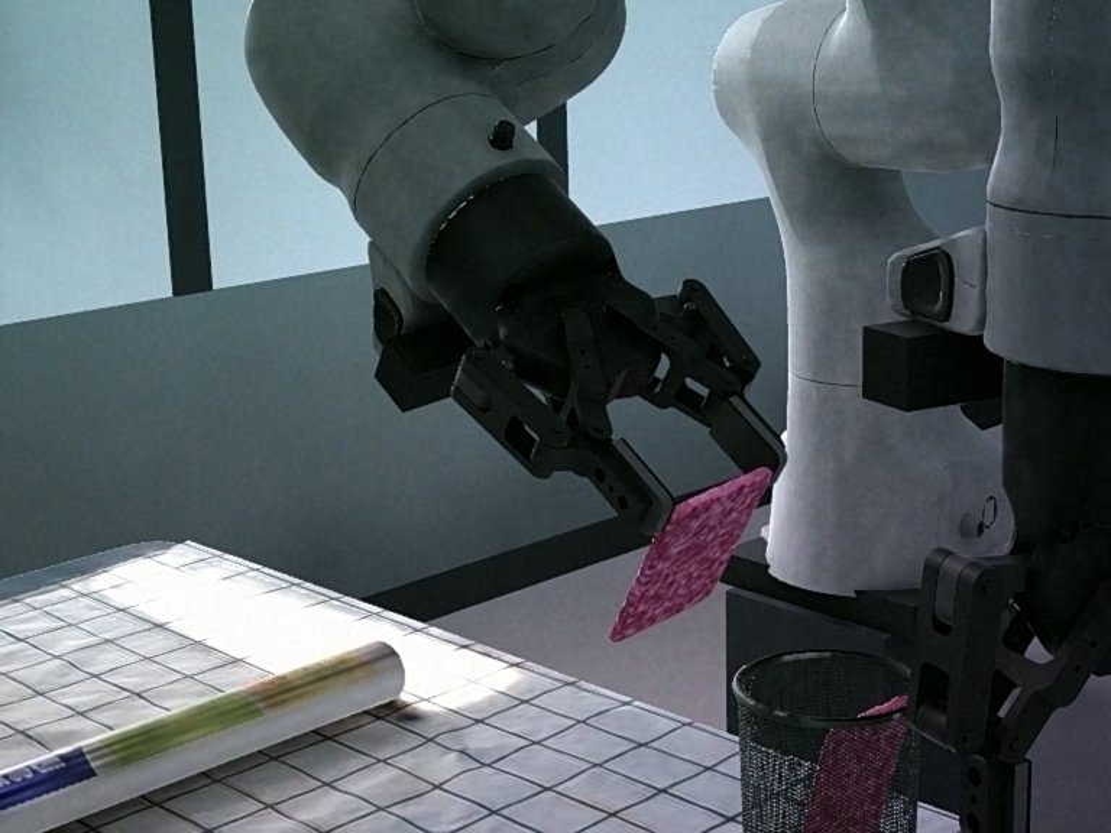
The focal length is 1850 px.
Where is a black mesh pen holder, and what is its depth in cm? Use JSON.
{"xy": [870, 720], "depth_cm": 81.8}
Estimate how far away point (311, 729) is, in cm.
107.2
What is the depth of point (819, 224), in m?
1.21
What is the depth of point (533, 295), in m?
0.80
